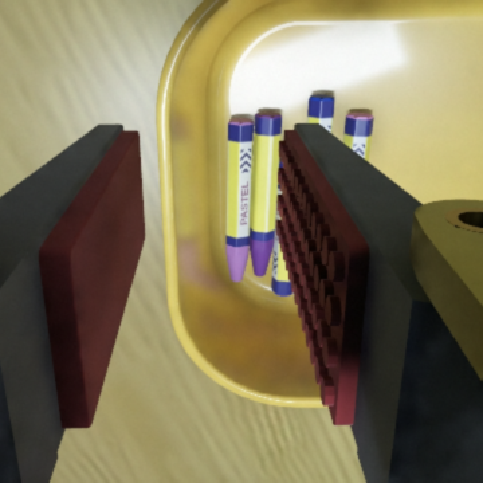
Operator: what's the forward distance to pixel (434,179) from the fingertips along the gripper's axis
Robot: about 0.140 m
Operator: Test item: indicate whether pixel (381,52) is located left or right of the gripper.
Robot: right
Operator: Along the gripper's forward direction, how far do the fingertips have left to pixel (381,52)?
Robot: about 0.141 m
Operator: sideways offset pixel (434,179) vs gripper
Robot: 0.097 m right
